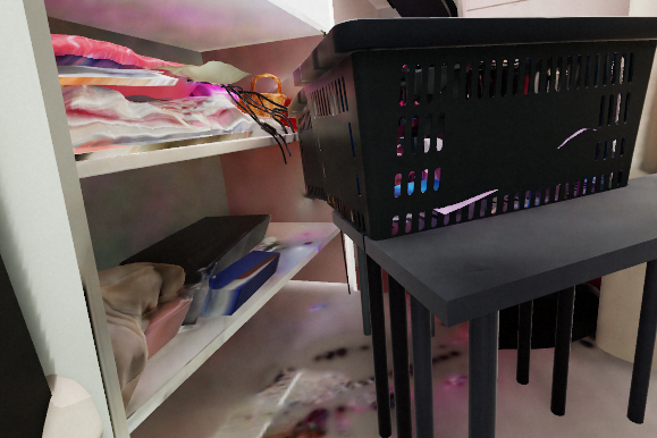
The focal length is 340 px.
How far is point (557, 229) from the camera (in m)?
0.346
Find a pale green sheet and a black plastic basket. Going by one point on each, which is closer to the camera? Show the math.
Pale green sheet: pixel (225, 74), depth ≈ 56.0 cm
Black plastic basket: pixel (477, 163), depth ≈ 38.4 cm
Compare the depths: 38.4 < 56.0
Closer: black plastic basket
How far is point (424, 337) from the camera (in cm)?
39.1
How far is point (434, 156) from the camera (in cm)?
36.4
